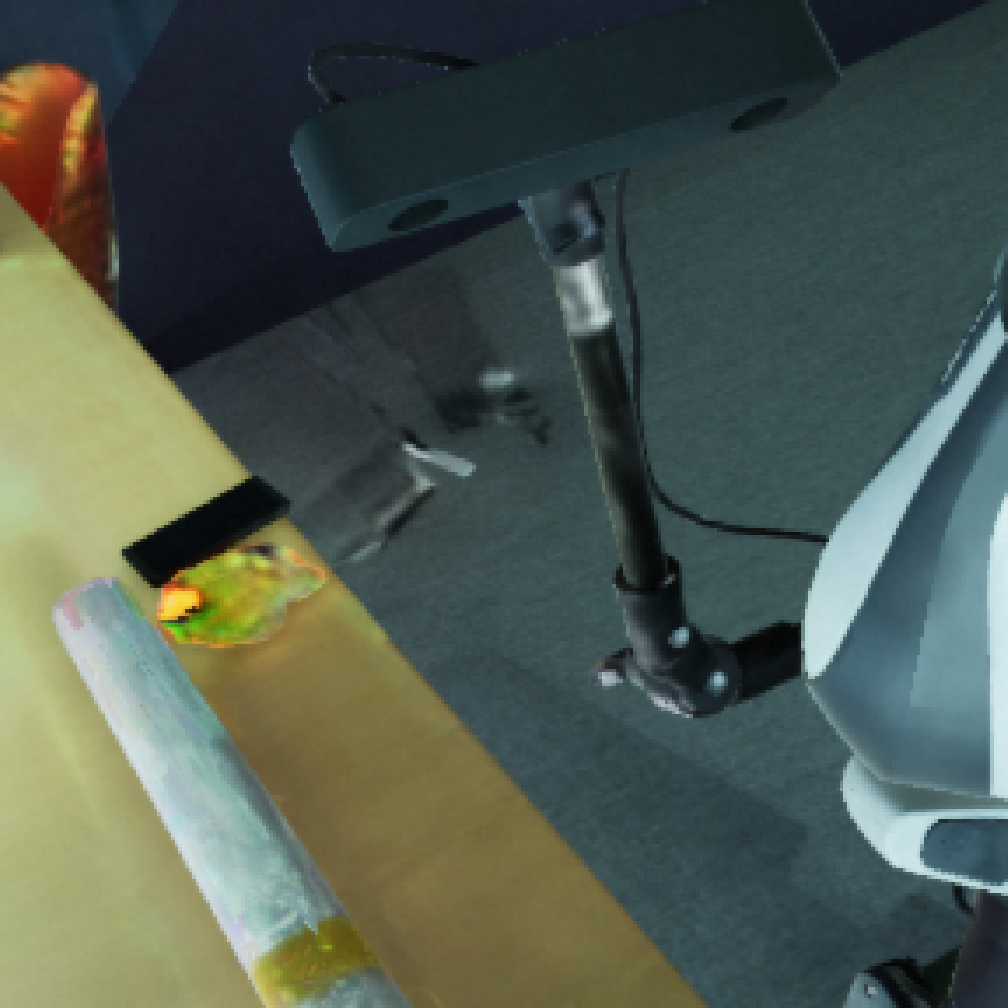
Quick one: is the crumpled green-yellow blob under 0.3 meters wide? (yes/no)
yes
distance the dark phone near [211, 530] and the long roll near [274, 873]
Reply in plain English.
Looks like 0.49 meters.
What is the distance between the camera and the long roll? Reply in plain English.
0.95 meters or so.
